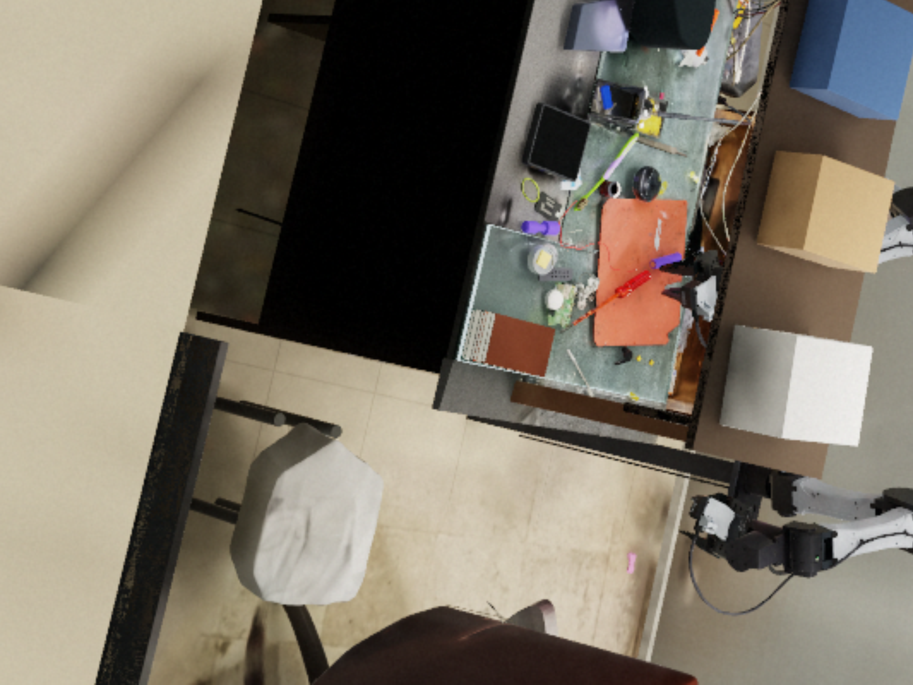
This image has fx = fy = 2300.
the carton at (819, 201) width (real): 0.20 meters
straight-line distance the carton at (819, 201) to the black square slab at (555, 131): 0.68 meters
